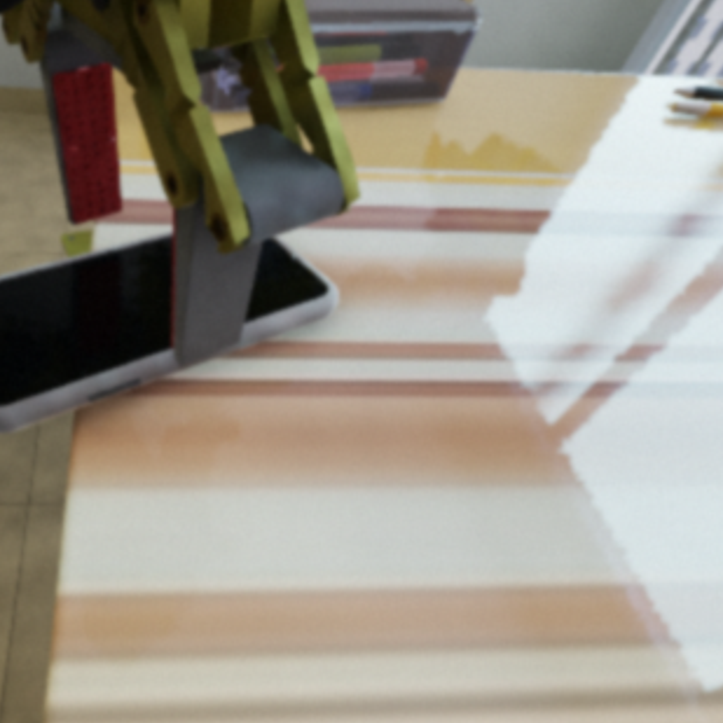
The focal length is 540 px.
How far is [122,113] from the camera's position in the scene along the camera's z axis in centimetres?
33.2

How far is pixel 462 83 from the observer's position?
0.498 metres

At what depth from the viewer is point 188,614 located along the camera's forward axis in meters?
0.131

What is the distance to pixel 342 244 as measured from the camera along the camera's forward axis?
28.5 centimetres

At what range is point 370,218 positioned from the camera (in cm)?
31.0

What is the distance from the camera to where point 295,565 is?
0.154 metres

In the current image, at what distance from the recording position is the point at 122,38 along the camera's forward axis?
11.2 cm

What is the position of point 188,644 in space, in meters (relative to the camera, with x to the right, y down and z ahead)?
(-0.045, 0.073, 0.126)

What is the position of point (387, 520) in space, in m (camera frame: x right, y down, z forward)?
(0.002, 0.051, 0.177)

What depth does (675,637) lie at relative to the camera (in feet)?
0.601

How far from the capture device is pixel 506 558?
0.598 ft

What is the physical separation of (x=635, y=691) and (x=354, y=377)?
11.7cm

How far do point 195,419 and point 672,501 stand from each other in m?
0.156

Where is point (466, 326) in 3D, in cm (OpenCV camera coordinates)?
(3.2, -1.1, 26.3)
